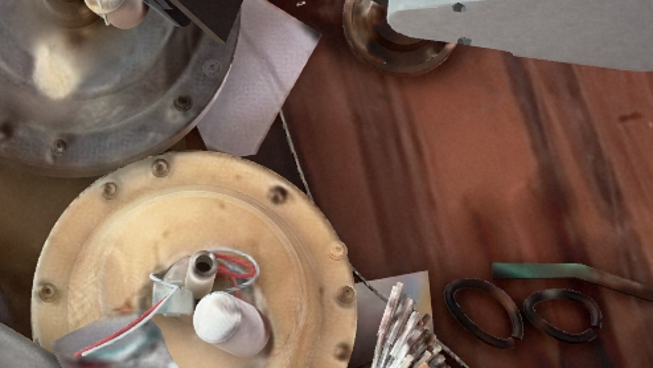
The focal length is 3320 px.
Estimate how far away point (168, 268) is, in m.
1.798
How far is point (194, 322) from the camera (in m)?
1.764
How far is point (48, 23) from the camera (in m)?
1.843
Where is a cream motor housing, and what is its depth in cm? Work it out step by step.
Position in the image: (239, 274)
Edge pixels: (38, 259), (348, 259)
Size in pixels = 348 - 38 = 310 px
Physical size ≈ 17.2 cm
Distance = focal length * physical size / size in pixels = 3320 * 17.2 / 310 = 184.2 cm
